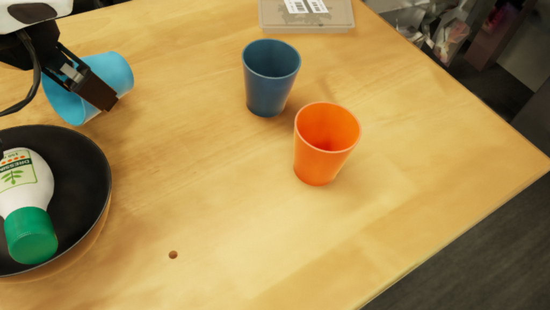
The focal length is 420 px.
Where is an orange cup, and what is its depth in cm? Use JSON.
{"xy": [319, 161], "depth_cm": 47.7}
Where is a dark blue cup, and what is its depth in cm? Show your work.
Location: (277, 78)
Edge pixels: (271, 38), (271, 117)
Apparent span = 117 - 38 = 79 px
True span: about 10.6 cm
Depth = focal length * true span / apparent span = 420 * 10.6 / 79 = 56.4 cm
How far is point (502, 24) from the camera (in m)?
1.73
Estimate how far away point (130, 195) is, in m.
0.49
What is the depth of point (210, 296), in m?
0.43
